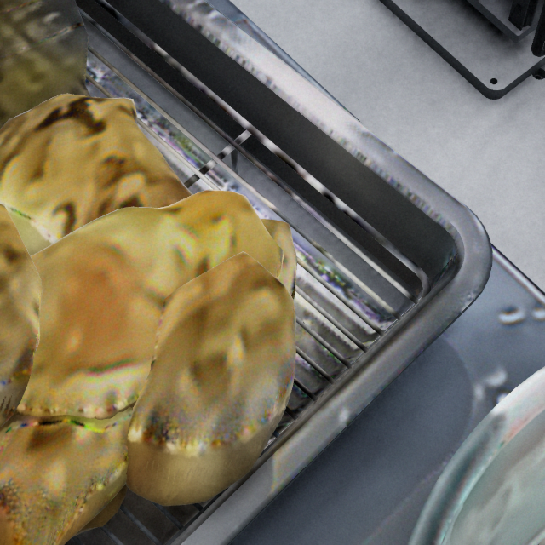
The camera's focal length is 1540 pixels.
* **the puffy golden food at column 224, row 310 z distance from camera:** 58.3 centimetres
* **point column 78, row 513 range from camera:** 57.3 centimetres
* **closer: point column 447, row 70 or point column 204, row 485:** point column 204, row 485
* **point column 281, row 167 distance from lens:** 70.6 centimetres
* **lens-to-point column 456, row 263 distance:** 64.6 centimetres
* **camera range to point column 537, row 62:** 136.1 centimetres
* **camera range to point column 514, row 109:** 135.6 centimetres
